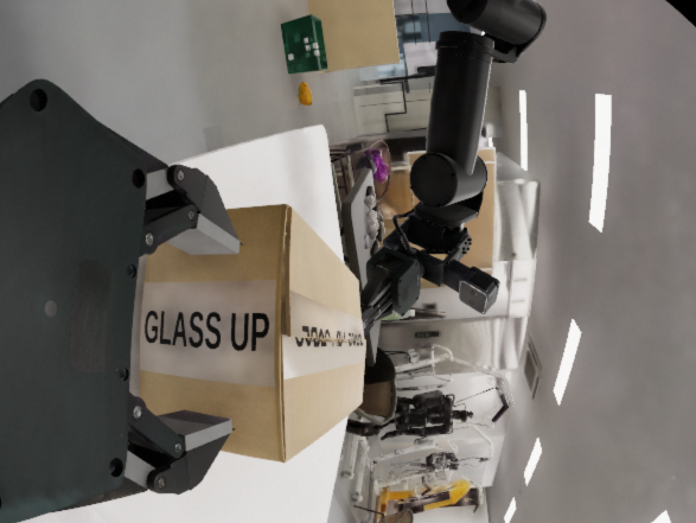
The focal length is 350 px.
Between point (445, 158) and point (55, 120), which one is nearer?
point (55, 120)

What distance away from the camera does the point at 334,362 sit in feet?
0.865

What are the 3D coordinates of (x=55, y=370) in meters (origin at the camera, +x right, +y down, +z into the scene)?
(-0.056, 0.021, 0.048)

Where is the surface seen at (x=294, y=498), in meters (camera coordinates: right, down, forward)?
(-0.079, 0.317, 0.393)

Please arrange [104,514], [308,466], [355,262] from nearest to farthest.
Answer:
1. [104,514]
2. [308,466]
3. [355,262]

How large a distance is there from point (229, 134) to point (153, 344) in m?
1.826

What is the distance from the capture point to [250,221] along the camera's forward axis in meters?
0.193

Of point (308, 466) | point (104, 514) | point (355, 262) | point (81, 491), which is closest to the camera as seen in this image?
point (81, 491)

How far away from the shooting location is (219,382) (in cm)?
17.3

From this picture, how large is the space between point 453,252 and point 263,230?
1.068 feet

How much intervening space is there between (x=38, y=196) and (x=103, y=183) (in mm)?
18

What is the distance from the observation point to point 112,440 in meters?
0.059

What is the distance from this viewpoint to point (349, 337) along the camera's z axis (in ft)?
1.029

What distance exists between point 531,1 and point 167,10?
152.3cm

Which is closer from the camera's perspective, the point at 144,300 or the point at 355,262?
the point at 144,300

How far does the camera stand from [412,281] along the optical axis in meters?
0.446

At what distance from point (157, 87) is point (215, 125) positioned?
47.2 cm

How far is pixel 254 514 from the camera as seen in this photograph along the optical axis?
290 millimetres

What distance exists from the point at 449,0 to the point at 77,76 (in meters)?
1.107

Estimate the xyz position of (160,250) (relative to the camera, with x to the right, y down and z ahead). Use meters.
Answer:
(-0.121, -0.006, 0.203)

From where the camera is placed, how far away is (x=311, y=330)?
0.208m

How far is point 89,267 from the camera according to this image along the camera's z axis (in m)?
0.059
